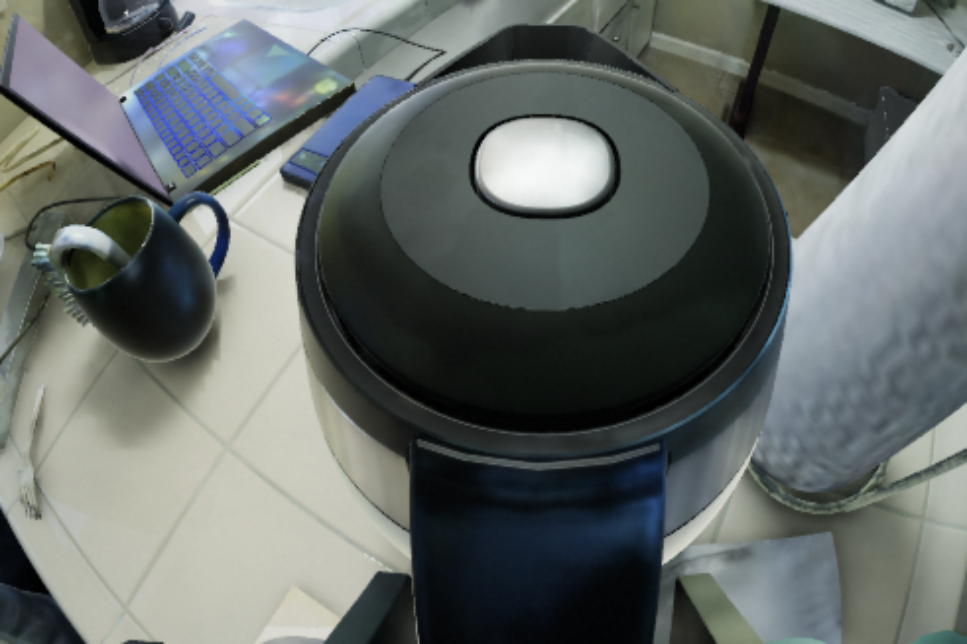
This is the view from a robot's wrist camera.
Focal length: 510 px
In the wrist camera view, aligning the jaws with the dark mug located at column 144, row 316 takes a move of 254 mm left and 59 mm up.
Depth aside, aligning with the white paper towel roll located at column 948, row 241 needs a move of 135 mm right and 84 mm up.
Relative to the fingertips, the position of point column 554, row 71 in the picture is higher.
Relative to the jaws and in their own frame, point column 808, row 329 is 124 mm right, 57 mm up and 115 mm forward.
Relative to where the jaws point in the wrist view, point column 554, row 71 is 119 mm up.
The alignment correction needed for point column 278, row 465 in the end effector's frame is 169 mm left and 34 mm down.
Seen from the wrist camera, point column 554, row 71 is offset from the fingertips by 3 mm right.
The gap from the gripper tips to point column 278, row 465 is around 265 mm.
